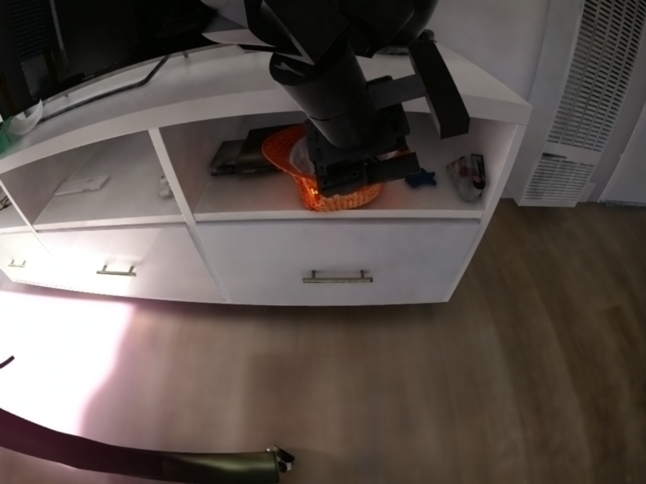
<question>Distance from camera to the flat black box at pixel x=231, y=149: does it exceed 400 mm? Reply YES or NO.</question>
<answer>YES</answer>
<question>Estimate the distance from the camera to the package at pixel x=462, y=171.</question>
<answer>around 480 mm</answer>
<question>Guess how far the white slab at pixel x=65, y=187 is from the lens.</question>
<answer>around 591 mm</answer>
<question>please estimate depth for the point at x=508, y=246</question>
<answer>around 929 mm</answer>
